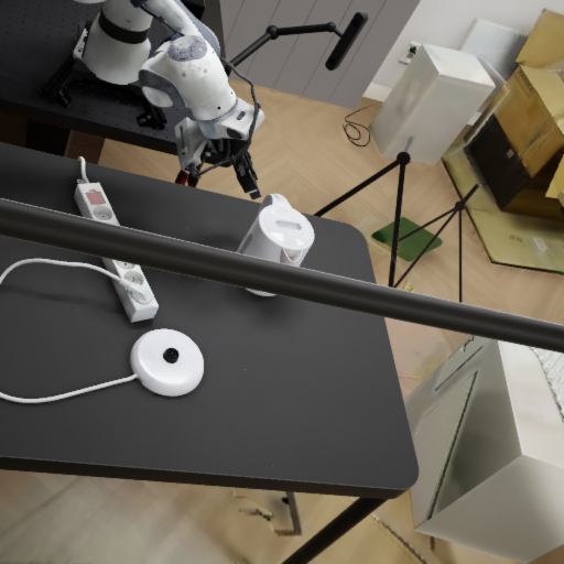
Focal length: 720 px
Question: Which sits further from the lens, point (x=126, y=204) or point (x=209, y=447)?
Answer: Point (x=126, y=204)

Question: Estimate the camera's range to point (x=339, y=392).
Answer: Approximately 1.46 meters

Question: From the viewpoint of this shot, is point (x=199, y=115) under 2.2 meters away?
Answer: Yep

Question: How far back from the lens is point (x=376, y=455)?
Answer: Approximately 1.40 meters

